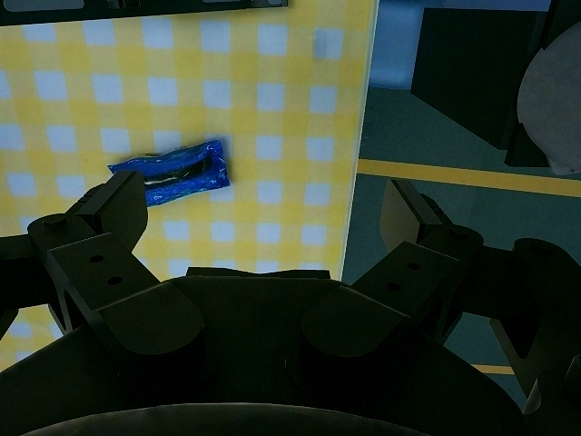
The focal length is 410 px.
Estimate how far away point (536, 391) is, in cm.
7.2
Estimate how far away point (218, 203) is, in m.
0.476
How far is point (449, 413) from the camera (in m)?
0.058
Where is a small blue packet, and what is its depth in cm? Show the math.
Pixel: (186, 179)
Endpoints: (164, 154), (174, 199)
Span in the image = sqrt((174 - 164)**2 + (199 - 154)**2) = 46 px
Actual span ~ 4.9 cm
Distance from the camera = focal length * actual span / span in the image = 410 * 4.9 / 46 = 43.7 cm
